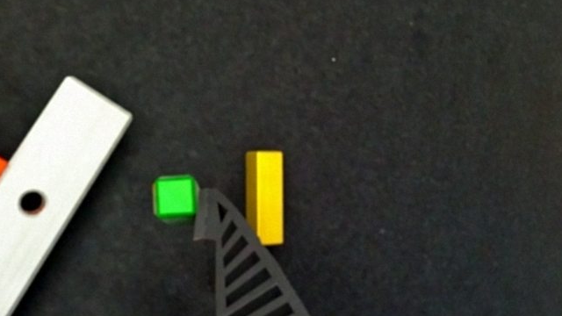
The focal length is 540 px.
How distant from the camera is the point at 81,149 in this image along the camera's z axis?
125 mm

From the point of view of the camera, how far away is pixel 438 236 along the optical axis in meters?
0.19

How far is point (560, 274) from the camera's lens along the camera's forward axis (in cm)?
22.2

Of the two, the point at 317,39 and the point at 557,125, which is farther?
the point at 557,125

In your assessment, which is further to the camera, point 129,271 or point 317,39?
point 317,39

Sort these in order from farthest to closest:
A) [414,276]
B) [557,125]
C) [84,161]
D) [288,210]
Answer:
[557,125] > [414,276] > [288,210] > [84,161]

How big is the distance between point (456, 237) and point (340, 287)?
2.00 inches

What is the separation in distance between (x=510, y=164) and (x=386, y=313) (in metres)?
0.08

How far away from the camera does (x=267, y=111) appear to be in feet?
0.53

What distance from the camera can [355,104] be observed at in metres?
0.18

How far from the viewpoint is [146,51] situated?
0.473 ft

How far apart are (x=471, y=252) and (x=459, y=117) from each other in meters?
0.05

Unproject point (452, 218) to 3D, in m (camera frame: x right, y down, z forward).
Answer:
(0.060, 0.021, 0.196)

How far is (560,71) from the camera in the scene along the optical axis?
224 millimetres

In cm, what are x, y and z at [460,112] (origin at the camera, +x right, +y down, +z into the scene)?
(6.4, -1.6, 19.8)

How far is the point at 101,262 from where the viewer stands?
138 millimetres

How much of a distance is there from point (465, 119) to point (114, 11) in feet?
0.42
